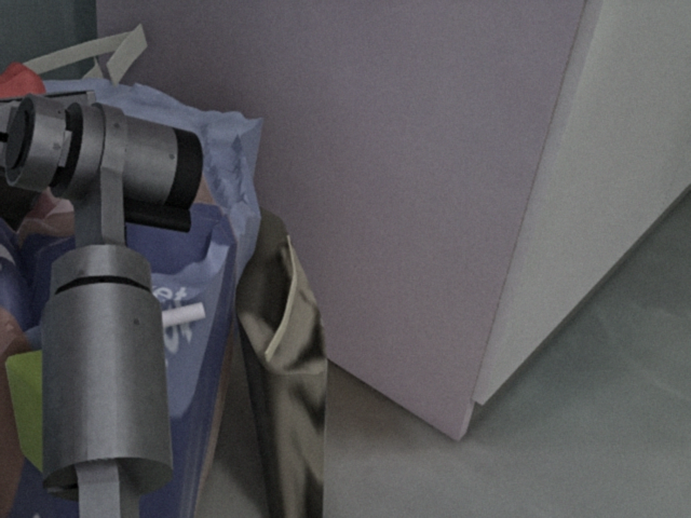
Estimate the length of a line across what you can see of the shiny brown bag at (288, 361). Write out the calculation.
Actual span ≈ 7.0 cm
Edges: (245, 369), (326, 356)
Span in the image = sqrt((326 - 245)^2 + (369 - 356)^2) = 82 px
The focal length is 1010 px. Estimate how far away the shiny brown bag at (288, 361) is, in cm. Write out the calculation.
Depth = focal length * actual span / span in the image = 1010 * 7.0 / 82 = 86.2 cm
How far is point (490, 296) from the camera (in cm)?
96.1
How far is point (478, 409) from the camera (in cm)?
110.1
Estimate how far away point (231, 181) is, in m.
0.851
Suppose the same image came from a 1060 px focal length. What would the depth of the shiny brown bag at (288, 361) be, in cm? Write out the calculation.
Depth = focal length * actual span / span in the image = 1060 * 7.0 / 82 = 90.5 cm
